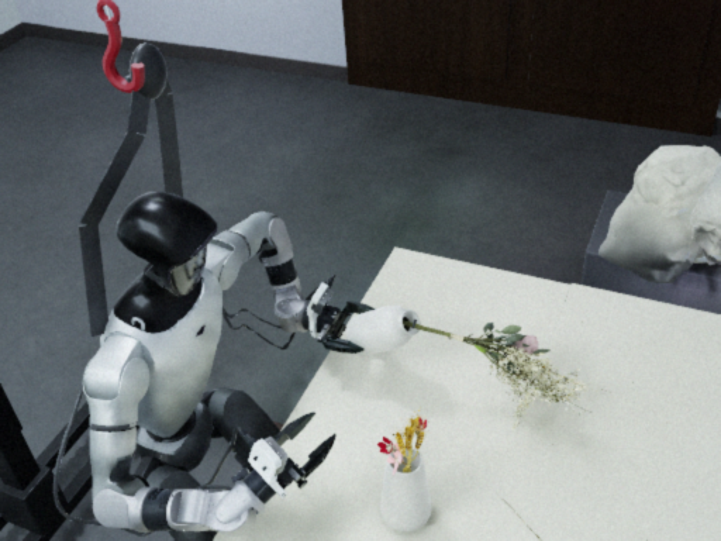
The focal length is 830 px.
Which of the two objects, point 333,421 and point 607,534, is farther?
point 333,421

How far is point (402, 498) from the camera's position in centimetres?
126.7

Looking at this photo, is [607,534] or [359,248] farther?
[359,248]

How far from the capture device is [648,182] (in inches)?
88.25

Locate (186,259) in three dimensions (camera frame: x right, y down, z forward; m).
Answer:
(-0.247, -0.015, 1.172)

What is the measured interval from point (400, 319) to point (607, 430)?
0.41 meters

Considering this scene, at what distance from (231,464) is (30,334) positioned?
96.2 cm

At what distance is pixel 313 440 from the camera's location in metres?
1.47

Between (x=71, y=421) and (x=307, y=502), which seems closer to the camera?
(x=71, y=421)

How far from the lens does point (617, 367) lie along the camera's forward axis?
1.56m

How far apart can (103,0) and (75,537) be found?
1.59 metres

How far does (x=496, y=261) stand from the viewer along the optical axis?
9.775 ft

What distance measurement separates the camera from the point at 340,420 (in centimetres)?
150.4

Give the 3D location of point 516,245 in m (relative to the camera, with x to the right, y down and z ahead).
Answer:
(0.572, -0.091, 3.040)

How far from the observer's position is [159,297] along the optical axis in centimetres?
127.4

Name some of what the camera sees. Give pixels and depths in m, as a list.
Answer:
- white vase (361,333): 1.494 m
- yellow flower bouquet (397,452): 1.229 m

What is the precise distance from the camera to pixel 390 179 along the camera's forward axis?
3430mm

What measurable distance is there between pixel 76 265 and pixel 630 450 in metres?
2.31
